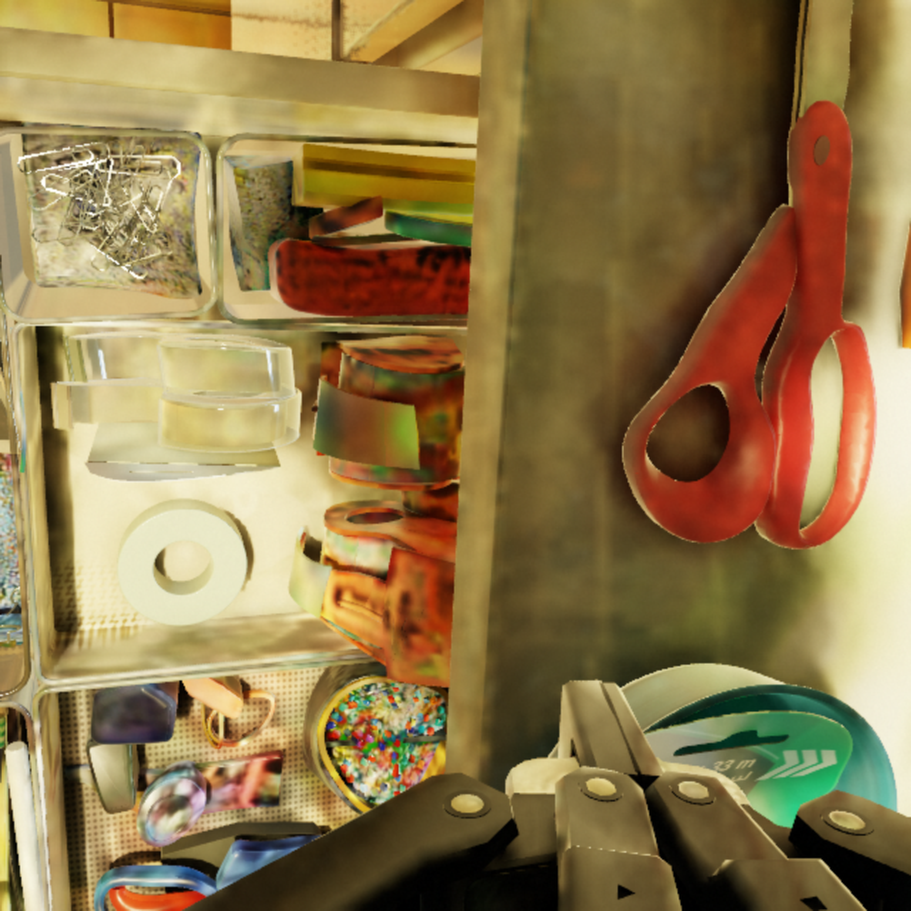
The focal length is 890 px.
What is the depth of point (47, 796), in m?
0.392
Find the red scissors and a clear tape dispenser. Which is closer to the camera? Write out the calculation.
Red scissors: at (759, 474), depth: about 25.5 cm
Clear tape dispenser: at (94, 356), depth: about 37.4 cm
Compare the depths: 25.5 < 37.4
Closer to the camera: red scissors
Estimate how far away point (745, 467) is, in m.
0.255
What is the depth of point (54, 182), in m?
0.337
